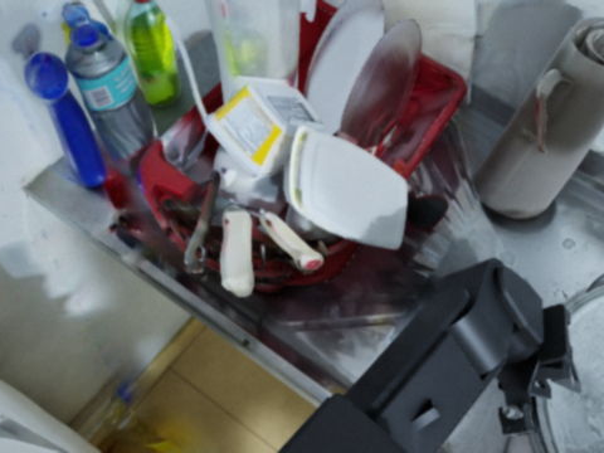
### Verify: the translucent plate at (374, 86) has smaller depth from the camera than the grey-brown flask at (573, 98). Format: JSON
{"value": false}

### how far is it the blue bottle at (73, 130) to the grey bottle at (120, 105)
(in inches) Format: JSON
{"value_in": 2.6}

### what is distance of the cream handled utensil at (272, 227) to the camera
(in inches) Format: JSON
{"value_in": 28.0}

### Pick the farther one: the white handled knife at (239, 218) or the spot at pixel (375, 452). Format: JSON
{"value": "white handled knife at (239, 218)"}

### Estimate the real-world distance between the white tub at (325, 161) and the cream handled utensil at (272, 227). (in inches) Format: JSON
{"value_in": 3.8}

